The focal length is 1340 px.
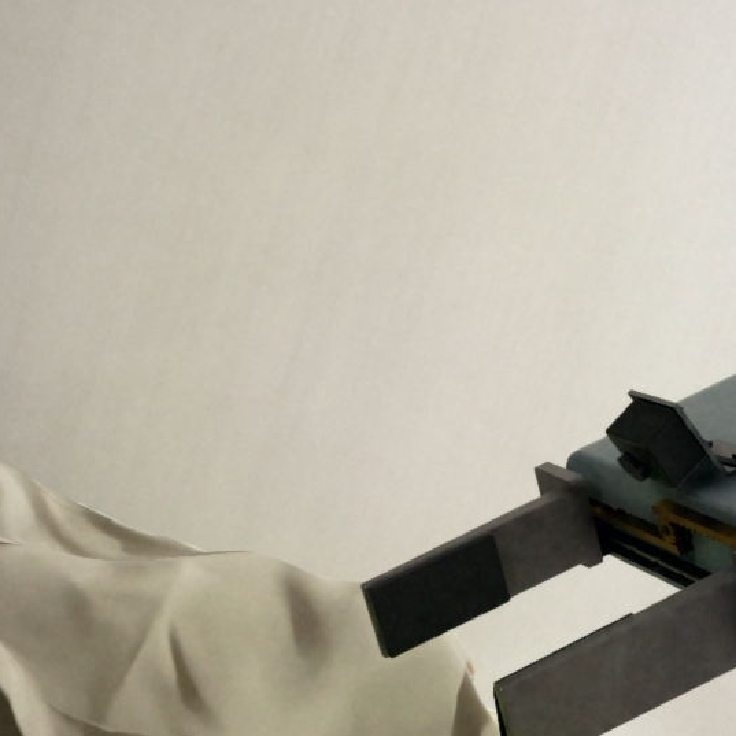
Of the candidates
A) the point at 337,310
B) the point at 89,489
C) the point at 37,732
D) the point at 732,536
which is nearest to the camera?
the point at 732,536

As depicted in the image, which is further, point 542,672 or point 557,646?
point 557,646

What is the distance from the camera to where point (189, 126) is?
1031mm

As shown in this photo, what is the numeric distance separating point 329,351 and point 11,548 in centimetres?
56.8

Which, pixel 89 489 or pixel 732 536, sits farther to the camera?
pixel 89 489

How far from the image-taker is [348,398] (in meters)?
1.18

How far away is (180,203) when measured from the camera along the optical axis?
104.2 centimetres

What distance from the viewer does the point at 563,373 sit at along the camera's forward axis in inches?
51.62

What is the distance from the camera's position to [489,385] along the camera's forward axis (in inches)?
49.68

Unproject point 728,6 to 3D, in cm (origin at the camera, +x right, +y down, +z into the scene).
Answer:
(35.1, -35.2, 131.3)

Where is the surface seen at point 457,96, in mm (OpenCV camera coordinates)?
(77, -233, 1161)

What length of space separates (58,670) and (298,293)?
23.01 inches

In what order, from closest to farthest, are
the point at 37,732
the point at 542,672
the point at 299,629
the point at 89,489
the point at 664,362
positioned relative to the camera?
the point at 542,672
the point at 37,732
the point at 299,629
the point at 89,489
the point at 664,362

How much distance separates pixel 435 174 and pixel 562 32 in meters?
0.18

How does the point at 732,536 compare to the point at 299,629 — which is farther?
the point at 299,629

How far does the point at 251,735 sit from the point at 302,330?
0.58 meters

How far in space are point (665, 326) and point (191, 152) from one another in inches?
22.36

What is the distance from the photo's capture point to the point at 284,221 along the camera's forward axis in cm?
109.7

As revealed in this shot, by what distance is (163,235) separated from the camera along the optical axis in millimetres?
1041

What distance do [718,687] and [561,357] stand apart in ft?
1.74

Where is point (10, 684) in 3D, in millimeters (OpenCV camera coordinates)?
(-141, 125, 528)

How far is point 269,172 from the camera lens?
1.08m

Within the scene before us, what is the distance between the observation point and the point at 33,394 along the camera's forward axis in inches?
39.89
